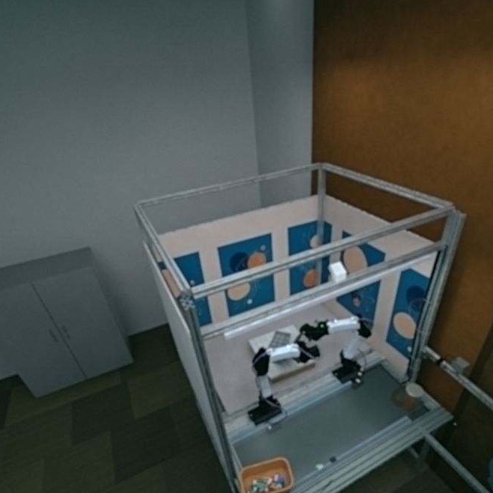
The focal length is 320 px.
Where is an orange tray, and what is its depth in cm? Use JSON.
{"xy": [257, 488], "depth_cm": 154.8}
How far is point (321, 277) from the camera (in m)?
2.665
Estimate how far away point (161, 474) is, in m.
2.418
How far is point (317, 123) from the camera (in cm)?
226.9
